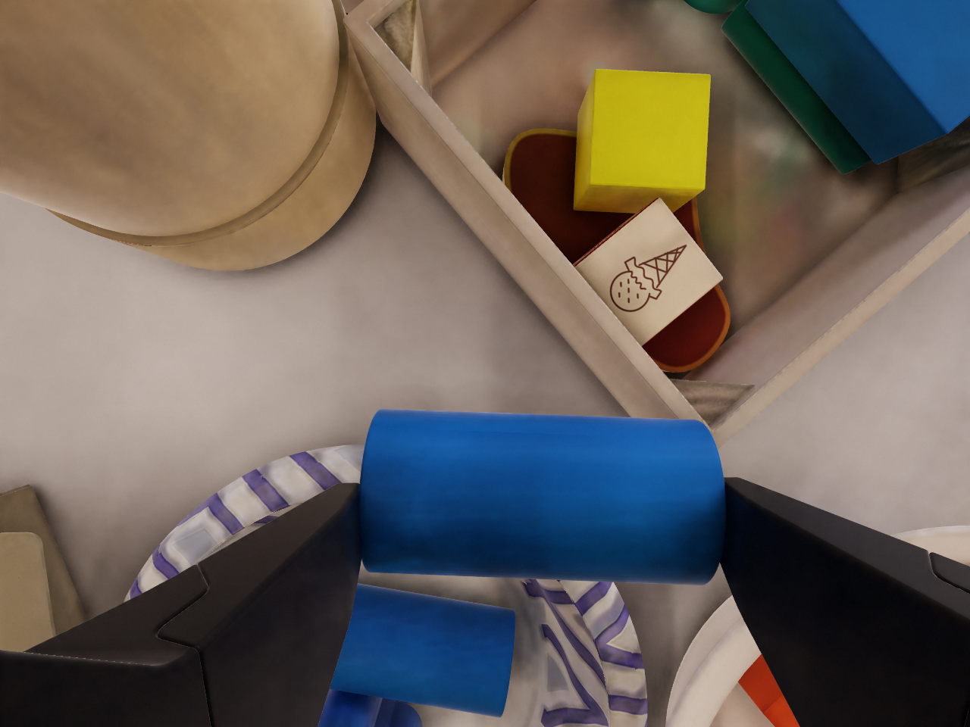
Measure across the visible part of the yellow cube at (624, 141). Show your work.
Real size ≈ 3.6 cm
Edge pixels: (576, 139), (706, 145)
Apparent size = √((706 - 576)² + (145 - 139)²) = 130 px
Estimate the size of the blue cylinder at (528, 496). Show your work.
Real size ≈ 5.9 cm
Edge pixels: (359, 490), (725, 503)
Apparent size = √((725 - 359)² + (503 - 490)²) = 366 px
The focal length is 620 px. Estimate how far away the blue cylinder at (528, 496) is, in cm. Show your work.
Depth = focal length · real size / apparent size = 620 · 5.9 / 366 = 10.0 cm
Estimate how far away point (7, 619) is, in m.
0.149
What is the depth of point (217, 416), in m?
0.202
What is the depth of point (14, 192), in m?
0.115
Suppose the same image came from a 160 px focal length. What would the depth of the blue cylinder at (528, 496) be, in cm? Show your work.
Depth = focal length · real size / apparent size = 160 · 5.9 / 366 = 2.6 cm
